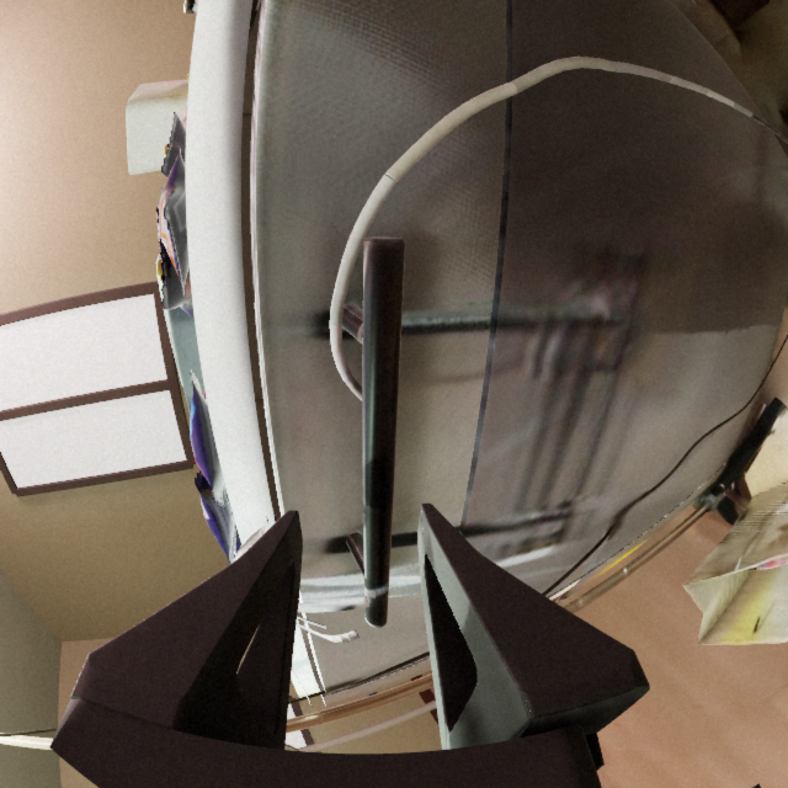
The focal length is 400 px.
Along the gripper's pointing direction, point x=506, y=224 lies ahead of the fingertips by 5.5 centimeters.
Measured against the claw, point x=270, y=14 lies left.
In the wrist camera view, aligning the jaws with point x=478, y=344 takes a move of 4.5 centimeters to the right and 3.7 centimeters up.
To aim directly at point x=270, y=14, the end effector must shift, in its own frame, up.
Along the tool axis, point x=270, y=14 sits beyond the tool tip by 2.3 centimeters.
